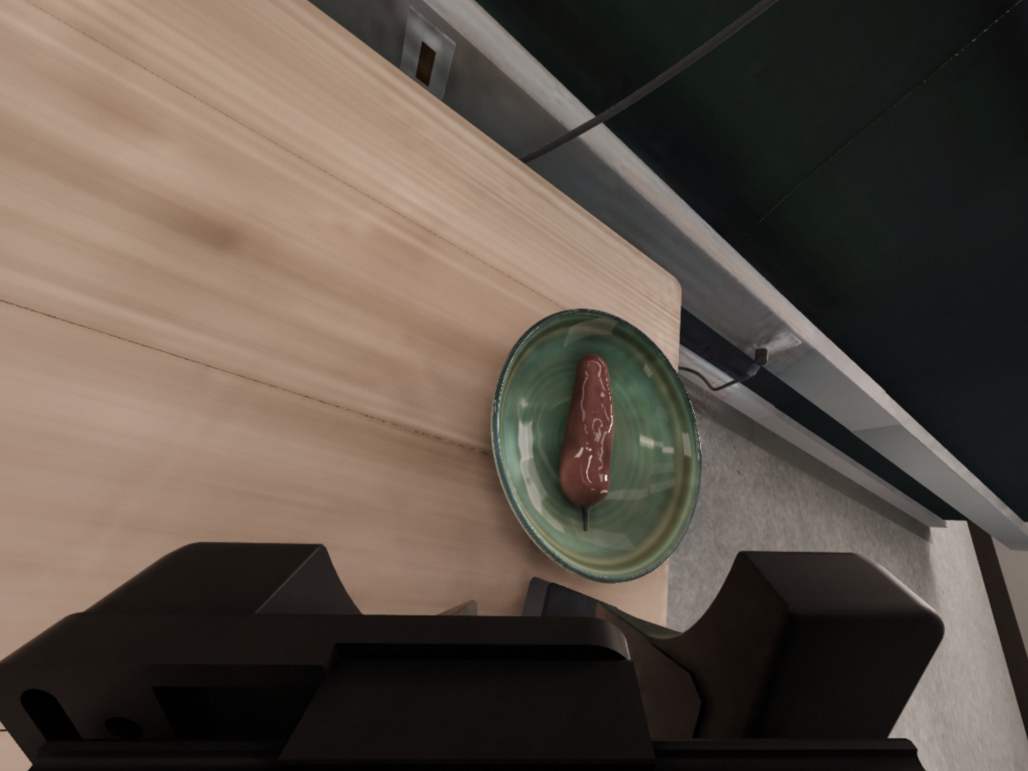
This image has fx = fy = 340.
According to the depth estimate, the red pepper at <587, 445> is 25.2 centimetres from the camera.
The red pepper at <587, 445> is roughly 3.8 centimetres across.
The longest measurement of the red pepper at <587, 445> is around 12.5 centimetres.
